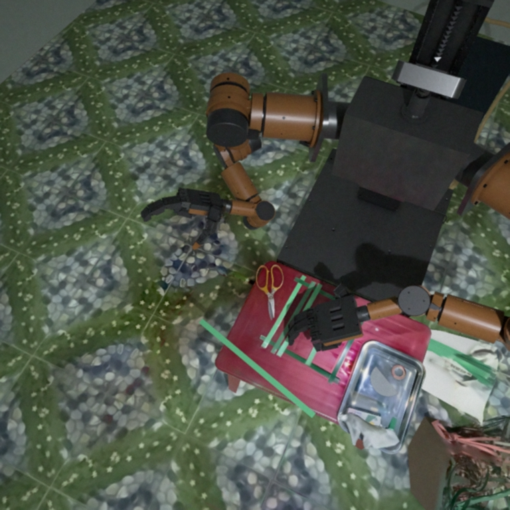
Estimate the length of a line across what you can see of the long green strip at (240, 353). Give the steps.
True size: about 47.8 cm
Opposite edges: (200, 320), (313, 415)
Size in pixels = sqrt((313 - 200)^2 + (415 - 320)^2) = 148 px
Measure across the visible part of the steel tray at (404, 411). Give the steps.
True size: about 20.9 cm
Opposite edges: (348, 385), (415, 409)
Size in pixels = sqrt((415 - 348)^2 + (409 - 385)^2) = 71 px
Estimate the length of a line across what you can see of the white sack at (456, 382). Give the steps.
True size: about 15.5 cm
Opposite edges: (445, 402), (463, 370)
Size in pixels = sqrt((463 - 445)^2 + (402 - 370)^2) = 37 px
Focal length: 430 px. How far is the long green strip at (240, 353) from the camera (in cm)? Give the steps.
Depth = focal length * true size / size in pixels = 430 * 47.8 / 148 = 138.9 cm
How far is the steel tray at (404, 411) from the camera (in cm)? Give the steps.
Depth = focal length * true size / size in pixels = 430 * 20.9 / 71 = 126.6 cm
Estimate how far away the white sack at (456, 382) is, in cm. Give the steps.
Depth = focal length * true size / size in pixels = 430 * 15.5 / 37 = 180.1 cm
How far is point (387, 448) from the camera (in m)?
1.29
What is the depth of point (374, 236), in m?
1.71
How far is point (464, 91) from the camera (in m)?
2.02
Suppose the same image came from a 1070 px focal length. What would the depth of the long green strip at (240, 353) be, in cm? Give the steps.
Depth = focal length * true size / size in pixels = 1070 * 47.8 / 148 = 345.6 cm
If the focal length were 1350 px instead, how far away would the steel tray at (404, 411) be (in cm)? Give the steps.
Depth = focal length * true size / size in pixels = 1350 * 20.9 / 71 = 397.4 cm
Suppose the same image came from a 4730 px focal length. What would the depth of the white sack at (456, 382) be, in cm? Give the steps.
Depth = focal length * true size / size in pixels = 4730 * 15.5 / 37 = 1981.5 cm
